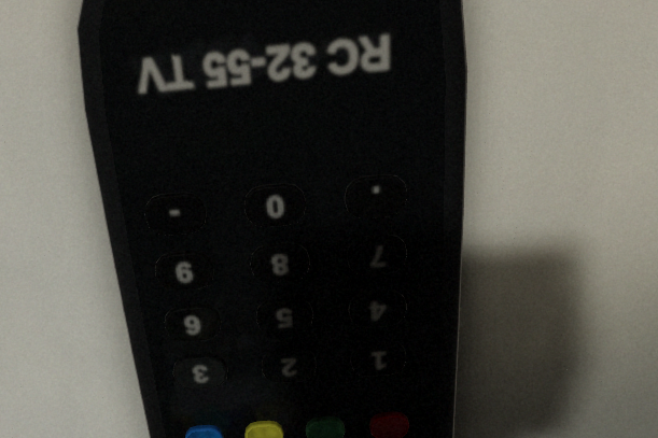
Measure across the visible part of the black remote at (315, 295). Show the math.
Real size ~ 4.8 cm
Edges: (120, 295), (460, 295)
Size in the image = 460 - 120 = 340 px
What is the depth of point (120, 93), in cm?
7.2
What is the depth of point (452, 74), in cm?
7.1
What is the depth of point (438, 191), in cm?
7.6
